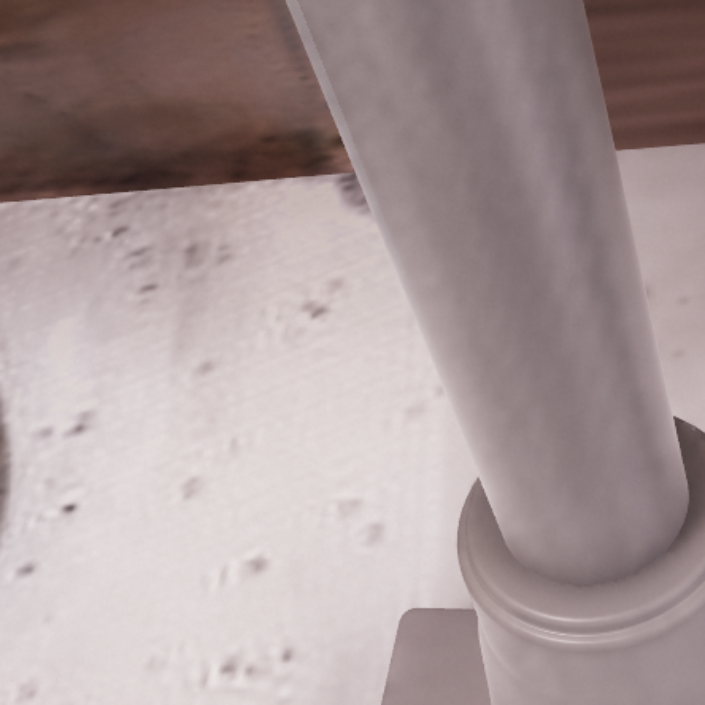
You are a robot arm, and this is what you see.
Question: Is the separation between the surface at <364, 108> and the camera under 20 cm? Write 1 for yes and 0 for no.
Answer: 1

